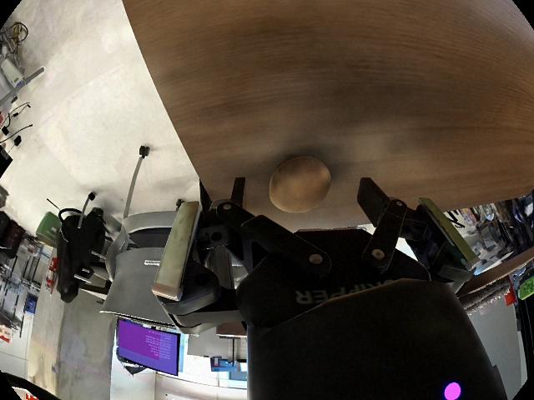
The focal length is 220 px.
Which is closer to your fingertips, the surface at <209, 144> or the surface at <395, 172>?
Should be the surface at <209, 144>.
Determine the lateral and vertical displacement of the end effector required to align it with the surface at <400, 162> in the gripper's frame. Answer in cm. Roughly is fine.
Roughly 10 cm right and 1 cm up.
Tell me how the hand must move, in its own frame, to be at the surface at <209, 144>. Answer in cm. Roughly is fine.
It's 7 cm left, 3 cm up and 1 cm forward.
